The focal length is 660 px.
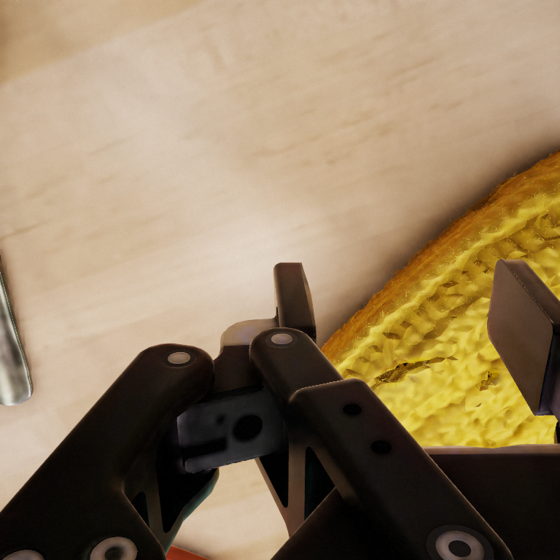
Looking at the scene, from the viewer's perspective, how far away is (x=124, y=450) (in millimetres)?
92

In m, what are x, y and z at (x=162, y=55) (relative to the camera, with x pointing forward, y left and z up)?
(0.240, 0.042, 0.081)

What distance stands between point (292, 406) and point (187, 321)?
18.7 centimetres

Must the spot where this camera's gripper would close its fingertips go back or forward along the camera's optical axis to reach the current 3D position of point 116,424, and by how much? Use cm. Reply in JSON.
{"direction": "back", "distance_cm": 7.3}

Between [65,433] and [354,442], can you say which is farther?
[65,433]

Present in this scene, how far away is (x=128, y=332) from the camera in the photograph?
28.4 centimetres

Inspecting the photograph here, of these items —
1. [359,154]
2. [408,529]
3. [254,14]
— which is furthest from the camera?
[359,154]

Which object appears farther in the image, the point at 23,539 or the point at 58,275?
the point at 58,275

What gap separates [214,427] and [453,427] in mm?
154

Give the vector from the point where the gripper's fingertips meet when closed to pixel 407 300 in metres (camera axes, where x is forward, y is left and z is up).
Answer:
(0.070, -0.017, -0.004)

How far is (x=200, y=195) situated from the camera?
26.1 centimetres

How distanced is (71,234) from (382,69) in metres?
0.137

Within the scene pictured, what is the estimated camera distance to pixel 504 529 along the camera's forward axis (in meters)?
0.082

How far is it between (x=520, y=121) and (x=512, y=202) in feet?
0.126

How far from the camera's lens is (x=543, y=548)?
0.079 meters

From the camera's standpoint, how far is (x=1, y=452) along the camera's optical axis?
0.308 metres

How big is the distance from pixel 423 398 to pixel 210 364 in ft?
0.466

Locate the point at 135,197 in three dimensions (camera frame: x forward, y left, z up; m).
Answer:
(0.261, 0.057, 0.033)

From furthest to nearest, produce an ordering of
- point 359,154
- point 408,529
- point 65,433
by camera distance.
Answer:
point 65,433, point 359,154, point 408,529

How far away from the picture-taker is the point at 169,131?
0.251 m

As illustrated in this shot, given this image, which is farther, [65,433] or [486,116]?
[65,433]

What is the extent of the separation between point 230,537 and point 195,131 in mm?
201

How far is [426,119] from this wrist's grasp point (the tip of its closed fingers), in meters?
0.106

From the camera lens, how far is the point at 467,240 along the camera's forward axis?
0.236 metres

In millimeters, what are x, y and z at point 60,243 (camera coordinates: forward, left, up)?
(268, 89, 15)

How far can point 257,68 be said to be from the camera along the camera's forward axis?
9.55 inches

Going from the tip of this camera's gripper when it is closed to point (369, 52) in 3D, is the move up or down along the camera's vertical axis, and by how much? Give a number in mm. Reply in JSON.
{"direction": "up", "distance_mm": 87}
